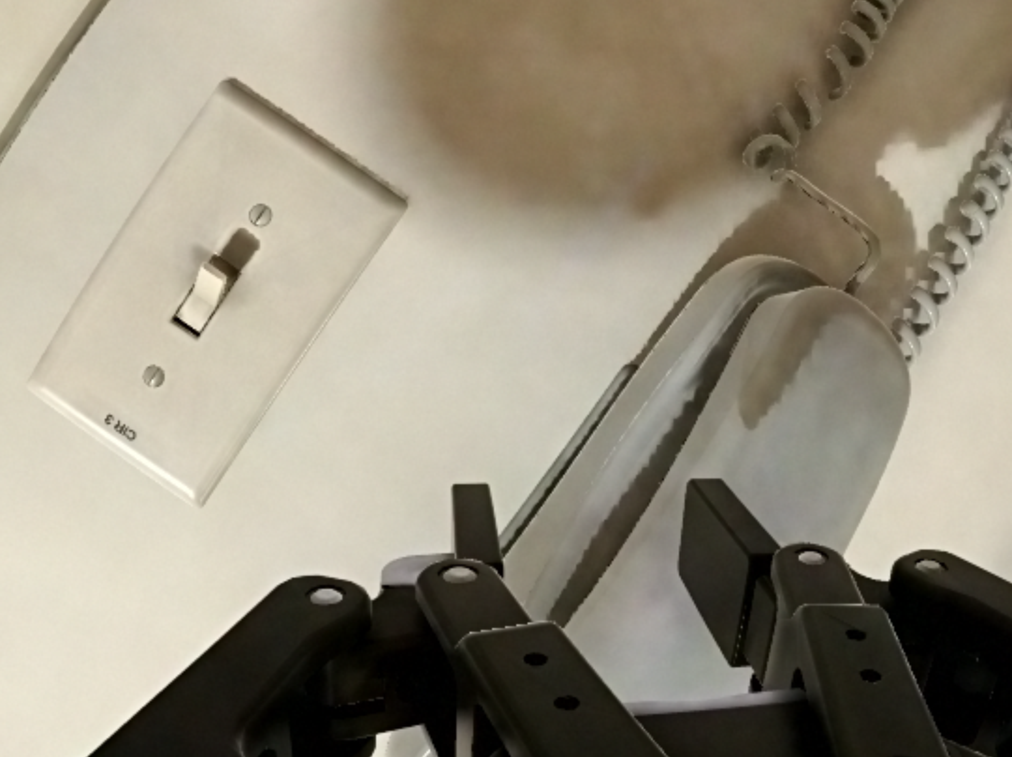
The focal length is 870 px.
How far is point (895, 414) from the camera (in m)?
0.204
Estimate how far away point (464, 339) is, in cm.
26.6
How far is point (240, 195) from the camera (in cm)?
25.1
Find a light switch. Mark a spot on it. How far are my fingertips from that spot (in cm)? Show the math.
Where the fingertips would meet: at (583, 523), depth ≈ 16.7 cm
Light switch: at (225, 182), depth ≈ 25.1 cm
Forward = object depth - fingertip depth = 25.1 - 16.7 = 8.4 cm
Right of the fingertips ≈ -9.1 cm
Down from the fingertips ≈ -8.8 cm
Distance = √(forward² + right² + down²) = √(8.4² + (-9.1)² + (-8.8)²) = 15.2 cm
